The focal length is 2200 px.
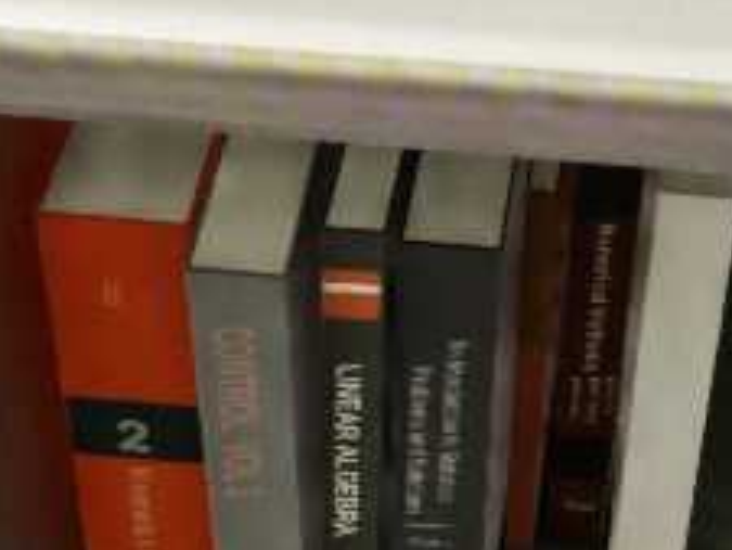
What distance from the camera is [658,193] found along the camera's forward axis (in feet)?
2.201

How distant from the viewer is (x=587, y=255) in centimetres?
74.6

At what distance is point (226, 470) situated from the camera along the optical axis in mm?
686

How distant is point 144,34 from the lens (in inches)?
19.46

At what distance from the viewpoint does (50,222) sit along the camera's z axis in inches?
25.58

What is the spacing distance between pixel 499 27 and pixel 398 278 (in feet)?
0.543

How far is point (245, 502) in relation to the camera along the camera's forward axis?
0.696 m

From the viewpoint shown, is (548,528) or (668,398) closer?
(668,398)

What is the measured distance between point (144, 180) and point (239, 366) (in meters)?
0.063

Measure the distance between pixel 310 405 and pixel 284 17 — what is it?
222 millimetres

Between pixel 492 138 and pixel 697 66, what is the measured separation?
0.048 m

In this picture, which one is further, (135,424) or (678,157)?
(135,424)

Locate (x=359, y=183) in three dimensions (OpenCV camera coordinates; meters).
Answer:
(-0.002, -0.027, 0.646)

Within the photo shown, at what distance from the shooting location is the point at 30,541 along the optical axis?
73.1 centimetres

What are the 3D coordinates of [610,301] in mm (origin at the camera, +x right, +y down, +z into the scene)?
(83, 9, 760)

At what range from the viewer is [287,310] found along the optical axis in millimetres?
634

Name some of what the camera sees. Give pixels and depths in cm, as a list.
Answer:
- dark brown book (610, 190): 72.5 cm
- thin book (541, 200): 71.8 cm
